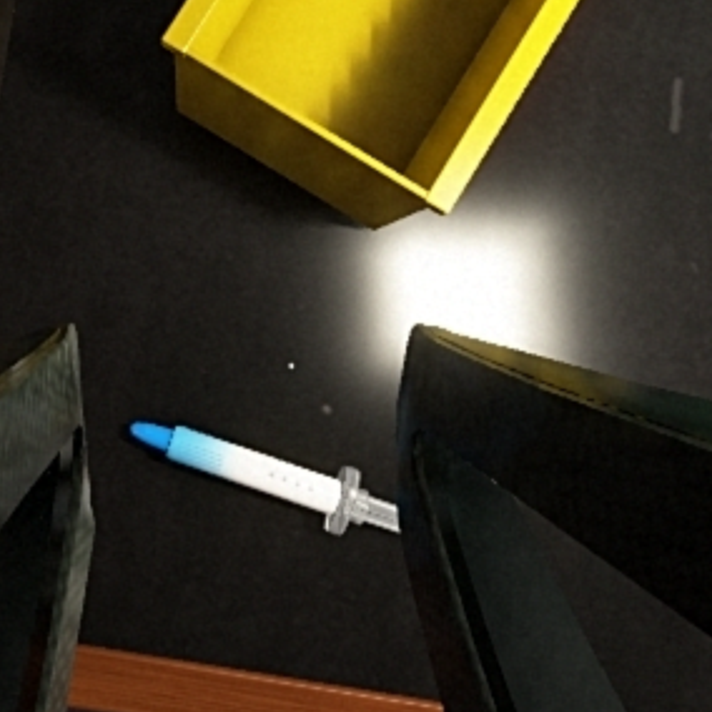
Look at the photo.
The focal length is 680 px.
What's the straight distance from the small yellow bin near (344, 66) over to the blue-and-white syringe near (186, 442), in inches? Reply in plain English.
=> The blue-and-white syringe near (186, 442) lies at a distance from the small yellow bin near (344, 66) of about 7.3 inches.
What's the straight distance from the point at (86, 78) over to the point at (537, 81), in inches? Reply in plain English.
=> The point at (537, 81) lies at a distance from the point at (86, 78) of about 8.3 inches.
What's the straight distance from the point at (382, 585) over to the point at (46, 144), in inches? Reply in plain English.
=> The point at (46, 144) lies at a distance from the point at (382, 585) of about 9.9 inches.
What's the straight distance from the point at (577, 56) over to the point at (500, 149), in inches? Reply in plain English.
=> The point at (500, 149) lies at a distance from the point at (577, 56) of about 2.3 inches.
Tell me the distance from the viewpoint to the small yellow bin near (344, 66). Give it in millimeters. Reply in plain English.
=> The z-distance from the camera to the small yellow bin near (344, 66) is 310 millimeters.
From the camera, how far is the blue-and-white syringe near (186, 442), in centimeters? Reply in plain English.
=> The distance from the camera to the blue-and-white syringe near (186, 442) is 29.2 centimeters.
